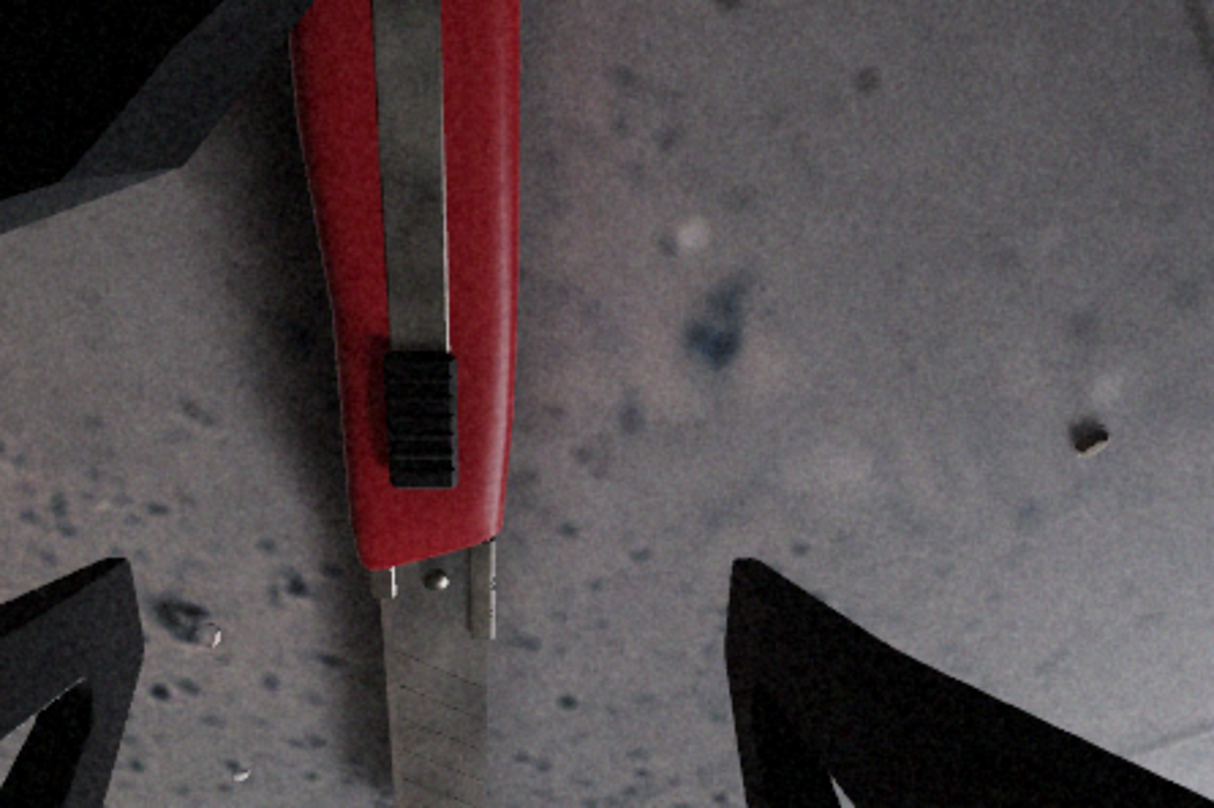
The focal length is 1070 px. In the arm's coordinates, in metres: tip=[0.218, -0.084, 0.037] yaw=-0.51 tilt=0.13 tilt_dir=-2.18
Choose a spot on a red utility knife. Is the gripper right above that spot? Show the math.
Red utility knife: pixel (417, 175)
Spot straight below the gripper: (458, 390)
Offset right in the picture ≈ -0.005 m
Offset up in the picture ≈ 0.036 m
Picture right, in the arm's axes = (cos(yaw), sin(yaw)) = (cos(-0.51), sin(-0.51)) = (0.873, -0.488)
Picture up, in the arm's axes = (-sin(yaw), cos(yaw)) = (0.488, 0.873)
Move = offset right × picture right + offset up × picture up = -0.005 × (0.873, -0.488) + 0.036 × (0.488, 0.873) = (0.013, 0.034) m
New position = tip + move = (0.218, -0.084) + (0.013, 0.034) = (0.231, -0.050) m
Length of the move = √(0.013² + 0.034²) = 0.036 m
Lined up (within 0.02 m)? 0.036 ≥ 0.02, so no
